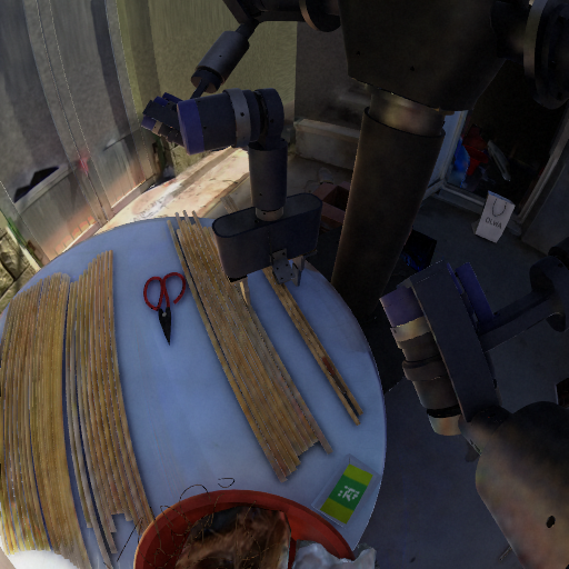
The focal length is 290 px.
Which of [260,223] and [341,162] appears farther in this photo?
[341,162]

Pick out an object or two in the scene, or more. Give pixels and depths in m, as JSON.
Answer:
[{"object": "clear plastic box", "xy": [337, 491], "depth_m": 0.309}, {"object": "tan stick", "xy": [68, 323], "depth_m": 0.471}]

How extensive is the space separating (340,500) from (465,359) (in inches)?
10.44

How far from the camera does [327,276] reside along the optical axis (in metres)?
0.957

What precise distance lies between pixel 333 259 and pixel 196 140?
2.641ft

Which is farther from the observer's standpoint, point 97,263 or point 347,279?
point 347,279

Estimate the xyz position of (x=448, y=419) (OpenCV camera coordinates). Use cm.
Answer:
(13.9, 11.5, 20.0)

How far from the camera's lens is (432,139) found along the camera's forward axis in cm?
39.7

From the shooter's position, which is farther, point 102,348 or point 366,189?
point 366,189

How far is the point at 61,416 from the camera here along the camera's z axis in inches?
14.17

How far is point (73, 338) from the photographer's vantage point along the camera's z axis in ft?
1.496

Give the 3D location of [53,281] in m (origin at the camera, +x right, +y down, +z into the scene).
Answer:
(-0.547, -0.007, 0.533)

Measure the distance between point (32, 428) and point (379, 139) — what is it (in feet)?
2.639

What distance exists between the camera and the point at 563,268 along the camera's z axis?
155mm

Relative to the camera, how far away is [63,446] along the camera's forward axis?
32.8cm

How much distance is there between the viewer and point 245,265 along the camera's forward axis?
1.329ft

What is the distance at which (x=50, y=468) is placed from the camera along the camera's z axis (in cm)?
29.8

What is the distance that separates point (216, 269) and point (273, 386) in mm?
263
